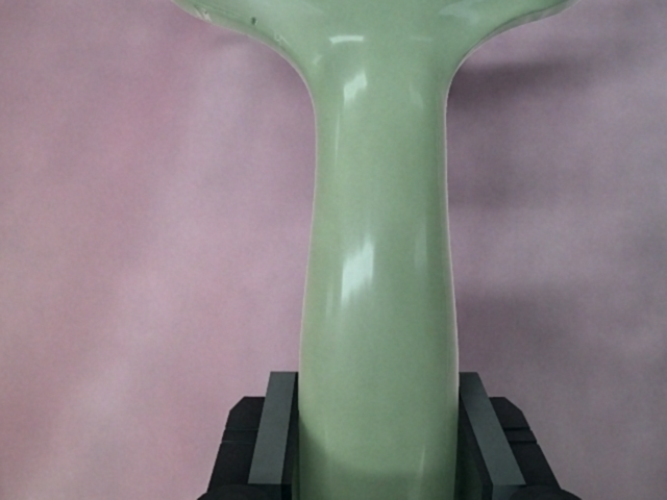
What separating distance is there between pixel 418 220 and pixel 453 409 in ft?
0.110

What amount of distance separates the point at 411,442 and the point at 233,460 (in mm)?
30

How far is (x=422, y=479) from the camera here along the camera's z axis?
0.371ft

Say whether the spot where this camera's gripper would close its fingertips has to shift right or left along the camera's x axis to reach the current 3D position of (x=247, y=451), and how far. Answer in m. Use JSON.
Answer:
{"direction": "left", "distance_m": 0.023}

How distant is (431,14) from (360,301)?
0.052 meters

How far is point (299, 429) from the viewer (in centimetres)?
11.9

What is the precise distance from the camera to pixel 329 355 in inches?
4.38

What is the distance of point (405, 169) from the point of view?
0.360 ft

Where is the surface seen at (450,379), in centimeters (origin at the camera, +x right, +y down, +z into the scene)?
(2.0, 2.2, 11.4)

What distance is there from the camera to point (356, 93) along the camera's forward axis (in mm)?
112

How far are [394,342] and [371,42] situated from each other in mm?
51

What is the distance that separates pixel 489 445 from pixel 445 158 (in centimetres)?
4.8

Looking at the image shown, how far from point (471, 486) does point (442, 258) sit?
37 millimetres

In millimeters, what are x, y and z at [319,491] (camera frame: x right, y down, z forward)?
(-2, 41, 115)

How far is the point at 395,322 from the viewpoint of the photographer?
10.9 centimetres

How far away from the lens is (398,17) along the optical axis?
116 millimetres

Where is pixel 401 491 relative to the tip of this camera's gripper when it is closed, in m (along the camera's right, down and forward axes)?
(0.003, 0.005, -0.020)

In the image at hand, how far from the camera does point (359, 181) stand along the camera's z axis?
110 mm

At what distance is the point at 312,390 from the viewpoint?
0.374ft

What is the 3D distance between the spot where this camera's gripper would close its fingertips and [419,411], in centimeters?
2.4

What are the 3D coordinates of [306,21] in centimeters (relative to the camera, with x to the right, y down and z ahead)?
(-0.5, -4.0, 11.8)
